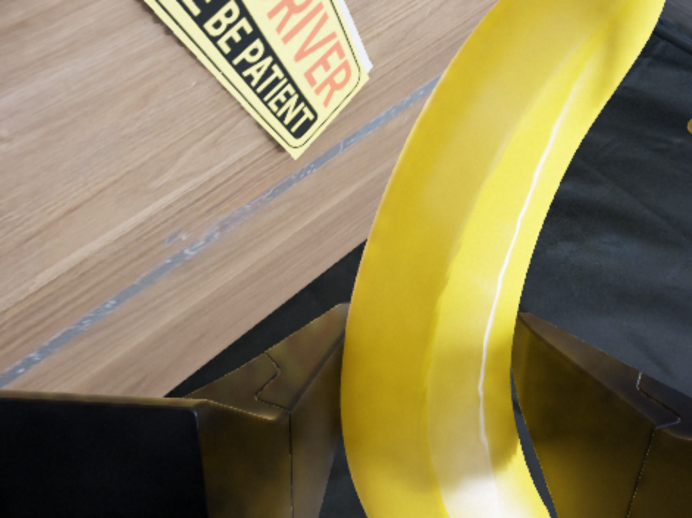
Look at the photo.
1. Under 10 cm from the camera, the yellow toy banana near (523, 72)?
Yes
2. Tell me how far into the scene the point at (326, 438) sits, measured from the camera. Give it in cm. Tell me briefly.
Roughly 8.2 cm from the viewpoint.
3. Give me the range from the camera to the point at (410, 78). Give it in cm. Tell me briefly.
Estimated at 46.3 cm.
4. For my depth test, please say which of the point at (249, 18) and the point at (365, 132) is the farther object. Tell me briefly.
It's the point at (365, 132).
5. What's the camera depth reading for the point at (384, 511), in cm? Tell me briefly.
Roughly 8.8 cm.
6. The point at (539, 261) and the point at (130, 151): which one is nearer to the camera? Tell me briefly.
The point at (130, 151) is in front.
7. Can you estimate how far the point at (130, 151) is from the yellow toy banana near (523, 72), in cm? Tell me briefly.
Just about 28.8 cm.
